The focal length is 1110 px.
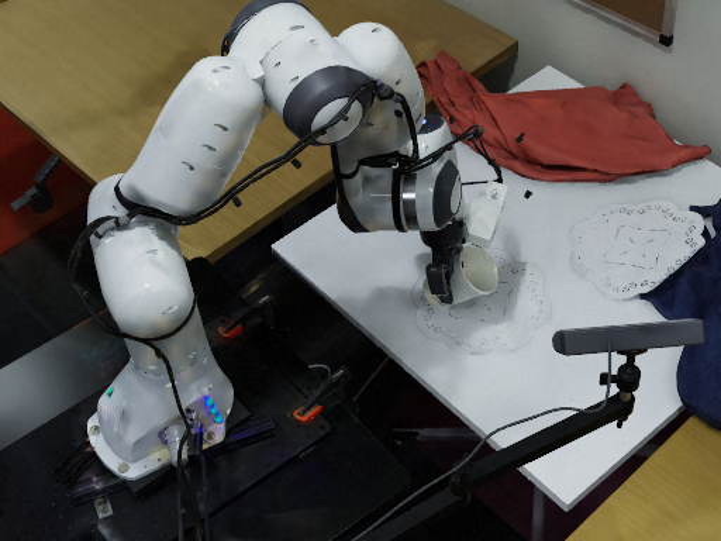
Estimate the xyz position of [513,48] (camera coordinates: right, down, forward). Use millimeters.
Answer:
(340, -494, 2475)

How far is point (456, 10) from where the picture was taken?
2.56 meters

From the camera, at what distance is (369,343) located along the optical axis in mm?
2853

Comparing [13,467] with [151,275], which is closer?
[151,275]

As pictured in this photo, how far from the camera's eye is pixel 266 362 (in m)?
1.77

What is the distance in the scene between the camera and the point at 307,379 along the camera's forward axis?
69.28 inches

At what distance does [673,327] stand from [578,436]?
0.556 ft

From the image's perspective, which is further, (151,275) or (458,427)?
(458,427)

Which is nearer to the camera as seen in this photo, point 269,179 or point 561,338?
point 561,338

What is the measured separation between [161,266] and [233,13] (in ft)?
4.58

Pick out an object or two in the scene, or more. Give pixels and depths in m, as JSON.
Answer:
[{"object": "white cup", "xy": [485, 278], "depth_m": 1.908}, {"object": "white paper doily", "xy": [623, 276], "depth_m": 1.986}, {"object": "red cloth", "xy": [555, 119], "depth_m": 2.183}]

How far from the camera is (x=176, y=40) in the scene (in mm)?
2571

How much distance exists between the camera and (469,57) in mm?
2444

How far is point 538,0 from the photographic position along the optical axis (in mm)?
2356

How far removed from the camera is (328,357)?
9.295 ft

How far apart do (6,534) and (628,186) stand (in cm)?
128.2

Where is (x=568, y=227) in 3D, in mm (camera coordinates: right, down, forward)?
(390, -81, 2084)

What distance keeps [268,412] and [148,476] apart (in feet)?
0.69
